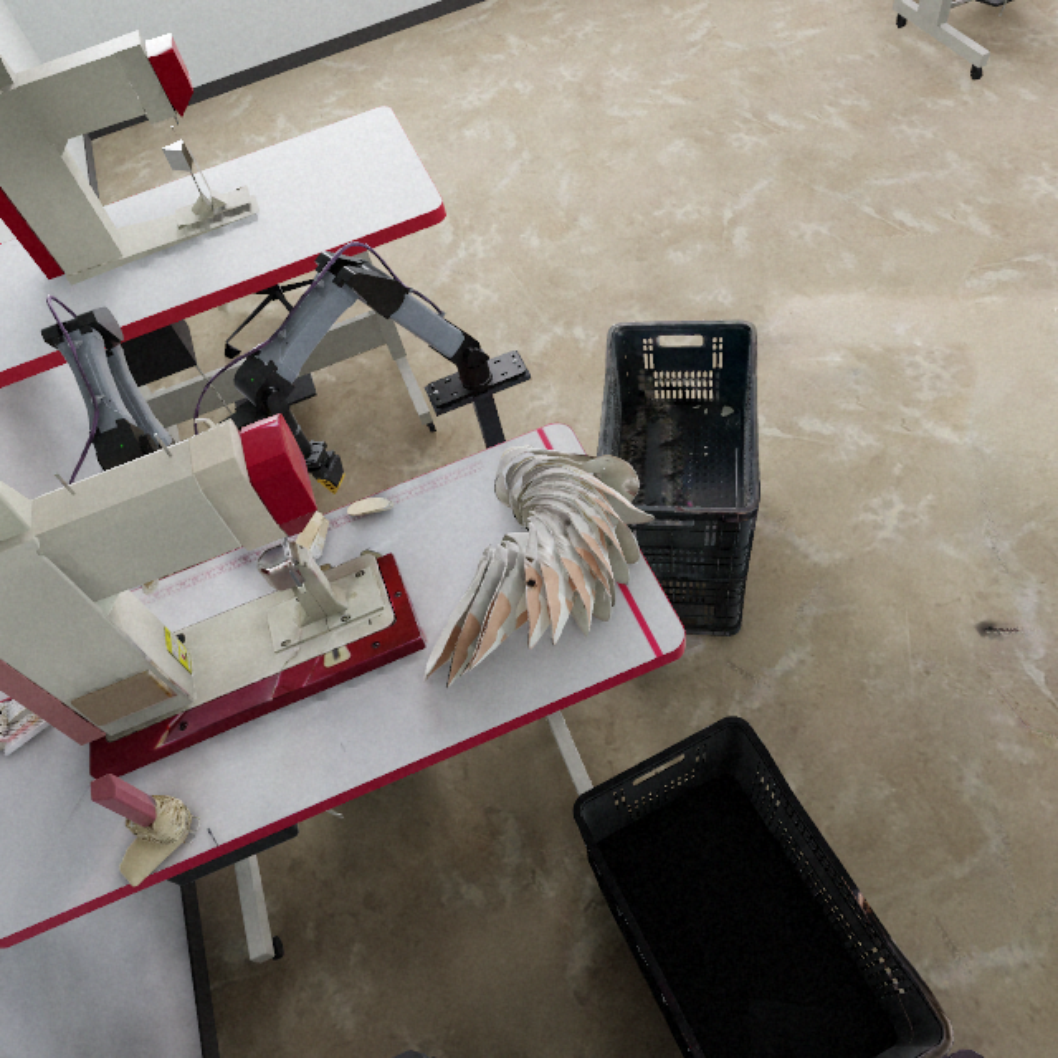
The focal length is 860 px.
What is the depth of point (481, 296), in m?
3.12
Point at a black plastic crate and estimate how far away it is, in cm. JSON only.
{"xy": [718, 599], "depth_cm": 210.2}
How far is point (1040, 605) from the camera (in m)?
2.16
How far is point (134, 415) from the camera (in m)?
1.54
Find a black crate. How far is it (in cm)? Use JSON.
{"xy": [705, 480], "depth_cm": 215.0}
